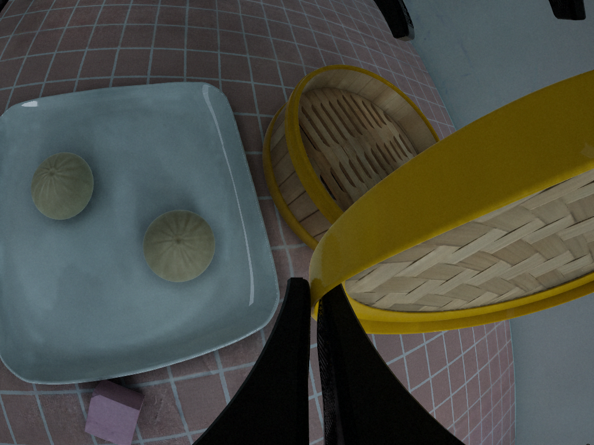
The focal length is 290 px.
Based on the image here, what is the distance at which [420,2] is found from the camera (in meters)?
0.52

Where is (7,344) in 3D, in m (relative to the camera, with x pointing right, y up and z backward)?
(-0.202, -0.085, -0.117)

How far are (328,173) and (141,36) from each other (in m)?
0.27

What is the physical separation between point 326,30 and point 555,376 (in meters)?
0.74

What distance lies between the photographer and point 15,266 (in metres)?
0.15

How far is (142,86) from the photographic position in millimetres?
222

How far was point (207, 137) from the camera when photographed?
25.0 cm

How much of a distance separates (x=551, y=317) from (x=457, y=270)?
445 millimetres

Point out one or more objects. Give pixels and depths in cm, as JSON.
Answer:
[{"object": "pink cube block", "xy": [113, 414], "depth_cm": 13.3}]

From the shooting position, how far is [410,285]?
0.14m

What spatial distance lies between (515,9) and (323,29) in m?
0.39

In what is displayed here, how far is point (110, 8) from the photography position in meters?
0.25

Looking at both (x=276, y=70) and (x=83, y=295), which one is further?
(x=276, y=70)

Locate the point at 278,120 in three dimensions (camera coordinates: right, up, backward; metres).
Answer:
(-0.018, 0.098, -0.267)

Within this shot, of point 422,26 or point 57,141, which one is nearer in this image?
point 57,141

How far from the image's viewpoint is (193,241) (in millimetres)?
182

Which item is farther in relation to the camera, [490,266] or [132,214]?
[132,214]

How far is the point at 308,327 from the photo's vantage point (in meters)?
0.07
